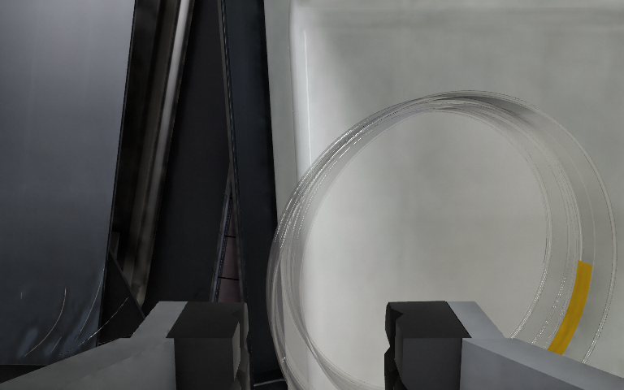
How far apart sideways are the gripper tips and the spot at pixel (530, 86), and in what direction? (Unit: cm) Right by 7 centimeters.
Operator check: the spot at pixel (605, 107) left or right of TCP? Right.
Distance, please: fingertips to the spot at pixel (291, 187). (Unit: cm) Approximately 7 centimeters.
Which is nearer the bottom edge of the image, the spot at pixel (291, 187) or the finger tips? The finger tips.
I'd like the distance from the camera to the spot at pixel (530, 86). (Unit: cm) Approximately 16 centimeters.
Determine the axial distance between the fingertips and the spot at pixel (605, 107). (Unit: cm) Approximately 8 centimeters.
